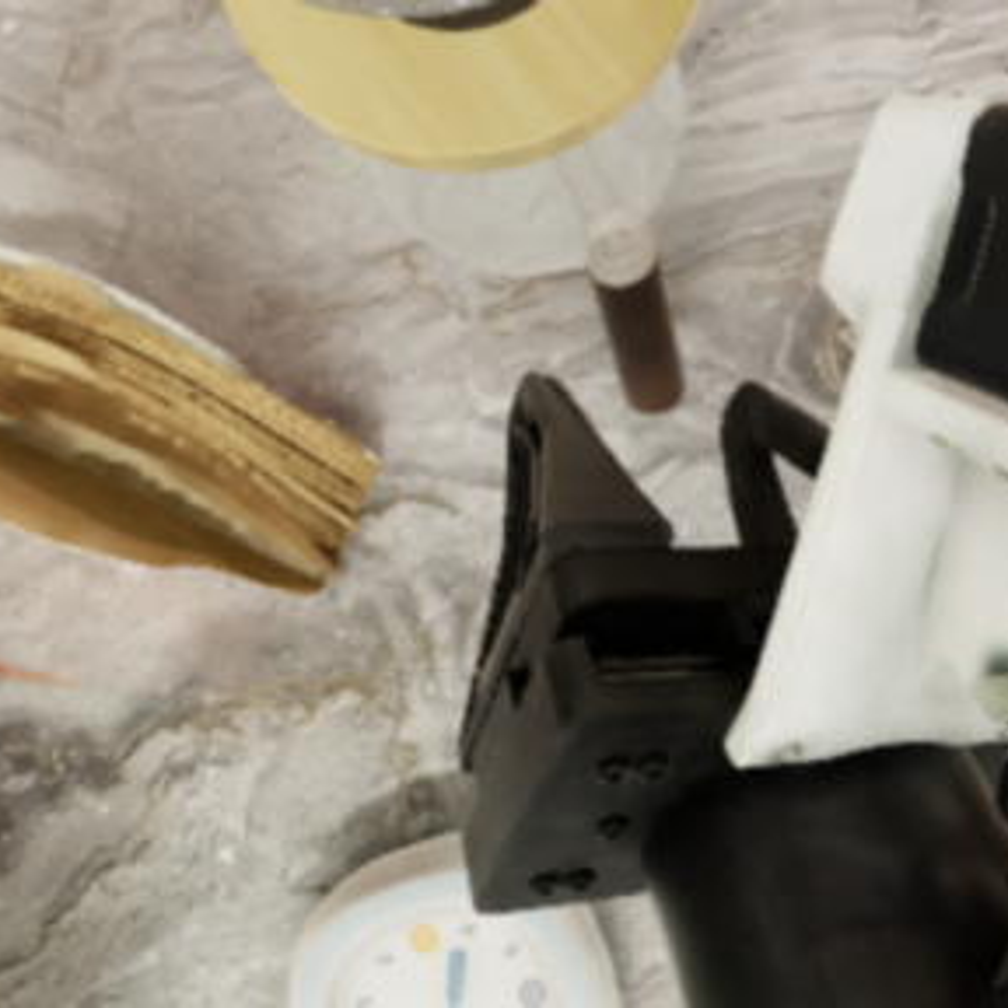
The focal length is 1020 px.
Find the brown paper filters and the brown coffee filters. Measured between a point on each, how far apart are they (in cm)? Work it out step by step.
Brown paper filters: pixel (68, 404), depth ≈ 28.9 cm
Brown coffee filters: pixel (61, 460), depth ≈ 33.3 cm
Difference in the image plane ≈ 2.8 cm
Depth difference = 33.3 - 28.9 = 4.4 cm
Distance = sqrt(difference in the image plane^2 + depth difference^2) = sqrt(2.8^2 + 4.4^2) = 5.2 cm
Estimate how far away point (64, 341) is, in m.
0.27
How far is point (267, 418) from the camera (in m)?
0.29
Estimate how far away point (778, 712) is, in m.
0.13
